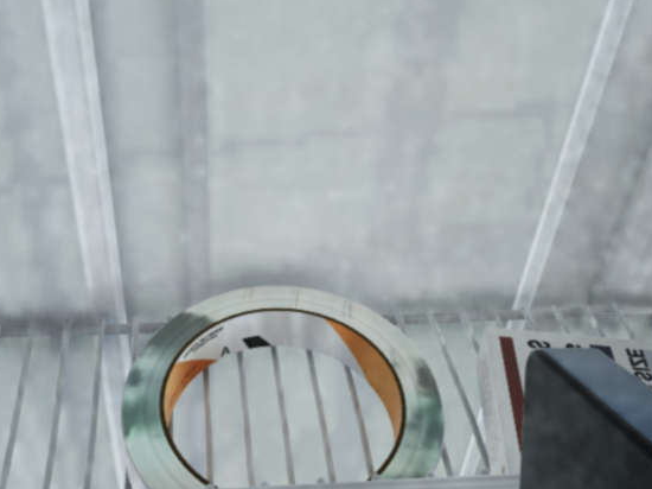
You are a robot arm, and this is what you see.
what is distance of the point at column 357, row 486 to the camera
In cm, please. 18.6 centimetres
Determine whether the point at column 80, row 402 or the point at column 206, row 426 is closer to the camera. The point at column 206, row 426
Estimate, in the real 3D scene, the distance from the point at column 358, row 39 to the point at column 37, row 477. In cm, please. 26.3 centimetres
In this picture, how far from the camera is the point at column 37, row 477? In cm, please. 37.2 centimetres
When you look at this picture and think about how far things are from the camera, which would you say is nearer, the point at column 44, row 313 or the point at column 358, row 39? The point at column 358, row 39
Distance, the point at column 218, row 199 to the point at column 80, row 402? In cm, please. 12.4 centimetres
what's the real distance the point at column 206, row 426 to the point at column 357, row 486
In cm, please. 9.7 centimetres
